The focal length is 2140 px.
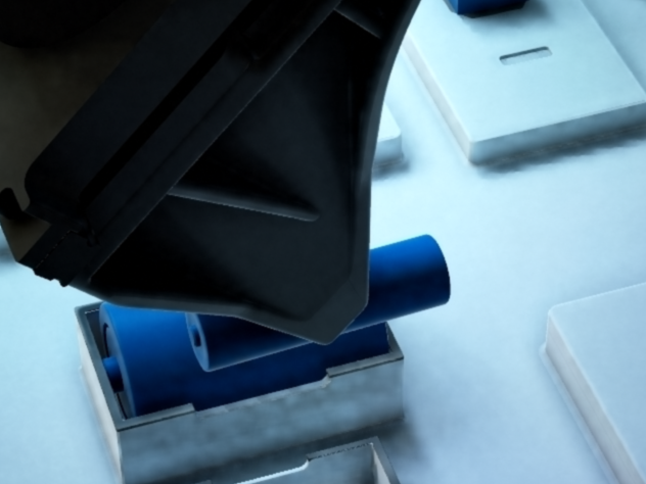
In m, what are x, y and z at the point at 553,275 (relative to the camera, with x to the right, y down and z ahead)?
(0.056, 0.008, 0.520)

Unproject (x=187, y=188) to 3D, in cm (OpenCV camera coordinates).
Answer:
(-2.1, -0.8, 33.8)

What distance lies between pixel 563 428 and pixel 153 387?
9.4 cm

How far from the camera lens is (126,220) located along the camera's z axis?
0.33 meters

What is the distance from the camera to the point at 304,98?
1.166 feet

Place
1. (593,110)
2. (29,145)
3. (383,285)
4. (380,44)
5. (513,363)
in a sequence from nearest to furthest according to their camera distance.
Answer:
(29,145)
(380,44)
(383,285)
(513,363)
(593,110)

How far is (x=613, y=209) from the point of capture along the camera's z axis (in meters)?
0.54

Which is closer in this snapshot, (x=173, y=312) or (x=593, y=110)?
(x=173, y=312)

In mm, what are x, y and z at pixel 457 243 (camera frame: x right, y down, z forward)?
(33, 0, 528)

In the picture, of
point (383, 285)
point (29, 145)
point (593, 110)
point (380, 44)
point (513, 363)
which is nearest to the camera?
point (29, 145)

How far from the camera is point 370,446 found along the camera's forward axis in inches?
18.31

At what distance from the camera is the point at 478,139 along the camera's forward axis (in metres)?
0.54

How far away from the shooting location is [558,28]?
22.63 inches

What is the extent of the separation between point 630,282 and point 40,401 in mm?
144

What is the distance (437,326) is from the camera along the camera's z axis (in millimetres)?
508

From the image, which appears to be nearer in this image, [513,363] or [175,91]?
[175,91]

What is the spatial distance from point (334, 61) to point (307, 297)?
0.180 feet

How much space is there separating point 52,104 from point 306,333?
0.10 metres

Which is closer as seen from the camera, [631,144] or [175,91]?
[175,91]

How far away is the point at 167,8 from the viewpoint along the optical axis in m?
0.30

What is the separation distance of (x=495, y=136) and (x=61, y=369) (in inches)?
5.00

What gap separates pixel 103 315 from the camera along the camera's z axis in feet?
1.56

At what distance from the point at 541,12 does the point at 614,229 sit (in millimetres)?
78
